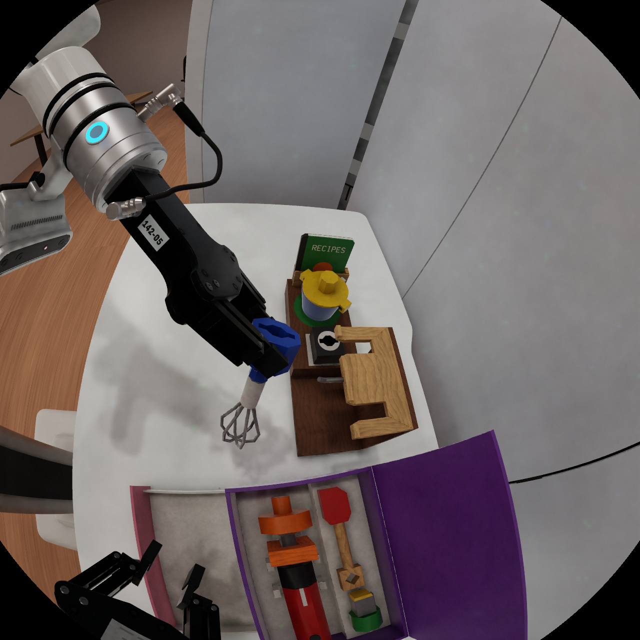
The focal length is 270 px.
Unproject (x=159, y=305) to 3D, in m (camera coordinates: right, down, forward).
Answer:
(-0.281, -0.025, 0.411)

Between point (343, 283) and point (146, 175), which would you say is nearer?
point (146, 175)

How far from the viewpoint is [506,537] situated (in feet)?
0.310

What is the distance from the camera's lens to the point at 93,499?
0.215m

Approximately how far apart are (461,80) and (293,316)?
507 millimetres

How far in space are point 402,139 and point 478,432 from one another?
1.958ft

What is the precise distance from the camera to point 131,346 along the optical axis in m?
0.358

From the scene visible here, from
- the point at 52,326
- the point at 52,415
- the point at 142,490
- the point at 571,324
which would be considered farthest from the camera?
the point at 52,326

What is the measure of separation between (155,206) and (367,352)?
1.292 feet

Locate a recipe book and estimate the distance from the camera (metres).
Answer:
[320,251], 0.390 metres

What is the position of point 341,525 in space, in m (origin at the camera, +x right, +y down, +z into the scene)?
(0.021, 0.204, 0.212)

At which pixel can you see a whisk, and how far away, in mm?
[253,393], 188 mm

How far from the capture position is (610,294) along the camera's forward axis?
149 millimetres

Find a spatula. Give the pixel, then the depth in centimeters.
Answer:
(335, 497), 22.8 centimeters

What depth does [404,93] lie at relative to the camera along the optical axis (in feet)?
1.450

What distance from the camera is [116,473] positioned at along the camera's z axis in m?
0.250

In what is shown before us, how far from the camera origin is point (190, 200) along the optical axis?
656 mm

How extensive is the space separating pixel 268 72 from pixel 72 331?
147.8 centimetres

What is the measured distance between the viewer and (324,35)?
364mm

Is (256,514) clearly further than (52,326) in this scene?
No
